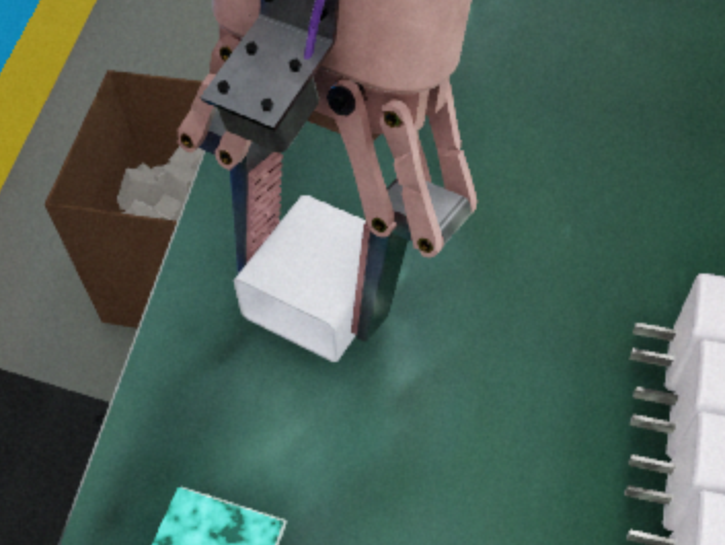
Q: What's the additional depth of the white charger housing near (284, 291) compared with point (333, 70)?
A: Just about 7.3 centimeters.
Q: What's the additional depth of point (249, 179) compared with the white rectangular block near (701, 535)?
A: Just about 5.9 centimeters.
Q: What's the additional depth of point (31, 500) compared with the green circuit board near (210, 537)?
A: Just about 50.7 centimeters.
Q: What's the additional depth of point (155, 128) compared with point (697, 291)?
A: Just about 94.0 centimeters.
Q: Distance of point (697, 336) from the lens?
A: Estimated at 36.1 centimeters.
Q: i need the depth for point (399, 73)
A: Somewhere near 30.2 centimeters.
